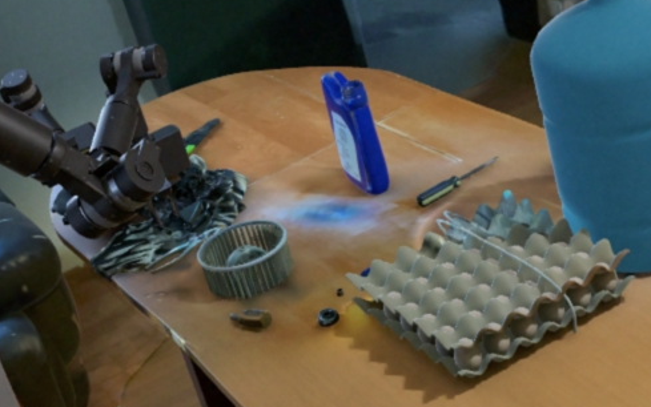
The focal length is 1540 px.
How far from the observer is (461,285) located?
221.8cm

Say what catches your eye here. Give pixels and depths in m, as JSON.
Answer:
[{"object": "large blue water jug", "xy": [649, 107], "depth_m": 2.116}, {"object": "blue oil bottle", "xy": [368, 146], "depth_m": 2.644}, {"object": "grey egg trays", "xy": [435, 306], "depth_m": 2.200}, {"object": "green handled wire stripper", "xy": [189, 142], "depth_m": 3.108}, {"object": "grey blower wheel", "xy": [236, 264], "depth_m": 2.524}]

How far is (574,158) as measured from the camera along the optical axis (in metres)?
2.201

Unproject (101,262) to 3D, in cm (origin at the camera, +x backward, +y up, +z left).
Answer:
(-273.4, -10.5, 39.6)

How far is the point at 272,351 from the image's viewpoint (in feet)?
7.660

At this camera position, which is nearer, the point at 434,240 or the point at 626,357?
the point at 626,357

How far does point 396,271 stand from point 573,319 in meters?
0.273

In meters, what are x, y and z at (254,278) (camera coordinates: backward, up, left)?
(-2.488, -0.121, 0.114)

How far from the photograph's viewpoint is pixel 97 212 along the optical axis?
2.298 meters

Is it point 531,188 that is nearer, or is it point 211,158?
point 531,188

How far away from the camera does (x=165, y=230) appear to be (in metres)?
2.759

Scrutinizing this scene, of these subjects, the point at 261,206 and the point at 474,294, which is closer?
the point at 474,294

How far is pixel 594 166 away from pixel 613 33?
19.3 cm

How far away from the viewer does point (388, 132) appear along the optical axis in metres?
2.921

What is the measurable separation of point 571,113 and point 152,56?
753 mm

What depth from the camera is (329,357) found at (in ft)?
7.478

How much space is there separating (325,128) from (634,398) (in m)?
1.163

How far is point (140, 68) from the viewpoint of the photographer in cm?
256.1
